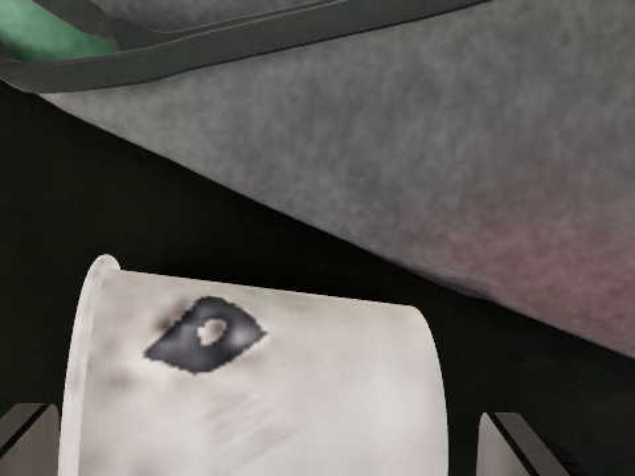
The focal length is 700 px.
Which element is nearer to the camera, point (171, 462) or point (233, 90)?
point (171, 462)

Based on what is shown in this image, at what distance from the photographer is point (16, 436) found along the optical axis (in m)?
0.12

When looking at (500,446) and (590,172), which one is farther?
(590,172)

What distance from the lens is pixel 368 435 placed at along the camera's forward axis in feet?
0.43

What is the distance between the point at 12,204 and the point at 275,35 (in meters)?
0.09

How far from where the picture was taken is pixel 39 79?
163 millimetres

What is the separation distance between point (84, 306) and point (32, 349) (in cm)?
6.5

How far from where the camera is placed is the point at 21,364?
190mm

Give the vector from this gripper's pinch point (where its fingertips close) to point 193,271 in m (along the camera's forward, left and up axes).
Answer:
(0.037, 0.023, 0.034)

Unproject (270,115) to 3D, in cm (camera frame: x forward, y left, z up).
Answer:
(15.6, 1.1, 2.8)

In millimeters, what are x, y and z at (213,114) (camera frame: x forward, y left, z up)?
(159, 24, 28)

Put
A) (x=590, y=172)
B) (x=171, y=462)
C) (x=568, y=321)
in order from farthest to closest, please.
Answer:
(x=568, y=321) > (x=590, y=172) > (x=171, y=462)

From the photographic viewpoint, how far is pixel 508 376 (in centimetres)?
18.7

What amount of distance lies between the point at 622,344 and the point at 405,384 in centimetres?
6.6

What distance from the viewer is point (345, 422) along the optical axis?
13.2cm

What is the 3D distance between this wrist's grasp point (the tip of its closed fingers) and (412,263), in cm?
5.6

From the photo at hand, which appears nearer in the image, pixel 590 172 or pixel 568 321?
pixel 590 172

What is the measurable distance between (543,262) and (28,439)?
0.11 metres

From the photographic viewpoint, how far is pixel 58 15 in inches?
6.46

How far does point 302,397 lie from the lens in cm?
13.3

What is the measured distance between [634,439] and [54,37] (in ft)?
0.60

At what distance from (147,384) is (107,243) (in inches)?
2.53

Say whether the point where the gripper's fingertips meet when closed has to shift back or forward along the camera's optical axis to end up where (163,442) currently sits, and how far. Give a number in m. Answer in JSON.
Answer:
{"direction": "back", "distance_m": 0.020}

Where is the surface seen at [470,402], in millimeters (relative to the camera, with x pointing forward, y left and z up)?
(188, -41, -45)

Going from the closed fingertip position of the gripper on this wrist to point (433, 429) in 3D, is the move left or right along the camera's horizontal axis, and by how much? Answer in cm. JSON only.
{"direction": "right", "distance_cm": 3.2}

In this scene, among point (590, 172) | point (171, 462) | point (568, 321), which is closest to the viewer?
point (171, 462)

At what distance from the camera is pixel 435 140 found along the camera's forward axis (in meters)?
0.15
